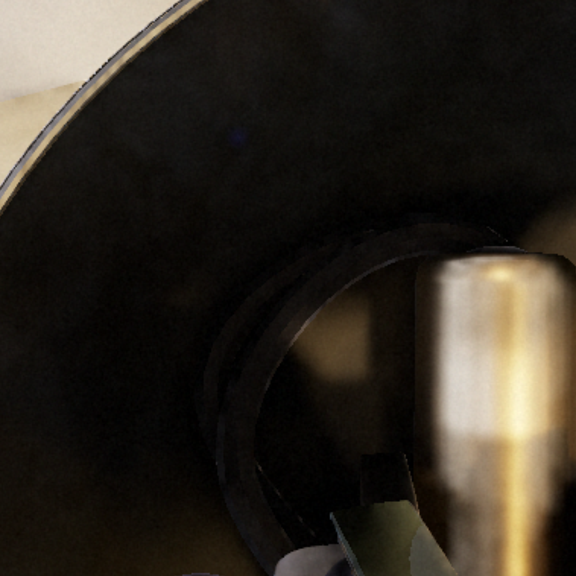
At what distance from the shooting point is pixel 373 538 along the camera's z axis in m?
0.113

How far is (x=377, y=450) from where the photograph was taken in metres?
0.176

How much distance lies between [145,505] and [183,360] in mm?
24

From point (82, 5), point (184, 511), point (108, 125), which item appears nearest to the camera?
point (108, 125)

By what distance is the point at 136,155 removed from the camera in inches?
5.26

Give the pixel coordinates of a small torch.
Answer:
(508,310)

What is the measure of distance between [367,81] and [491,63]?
0.065 ft

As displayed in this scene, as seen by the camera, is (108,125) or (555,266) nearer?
(108,125)

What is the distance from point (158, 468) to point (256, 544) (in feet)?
0.070

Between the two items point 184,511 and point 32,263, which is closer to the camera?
point 32,263

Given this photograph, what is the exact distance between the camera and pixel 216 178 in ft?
0.503

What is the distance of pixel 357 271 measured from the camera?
16.2 centimetres

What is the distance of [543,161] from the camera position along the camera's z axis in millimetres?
172

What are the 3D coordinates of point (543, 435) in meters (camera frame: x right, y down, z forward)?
(0.037, 0.021, 0.149)

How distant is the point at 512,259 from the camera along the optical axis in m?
0.150

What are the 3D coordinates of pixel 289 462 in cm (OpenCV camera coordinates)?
(0.0, 3.0, 17.6)

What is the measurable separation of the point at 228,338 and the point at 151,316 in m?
0.013

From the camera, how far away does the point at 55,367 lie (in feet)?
0.474
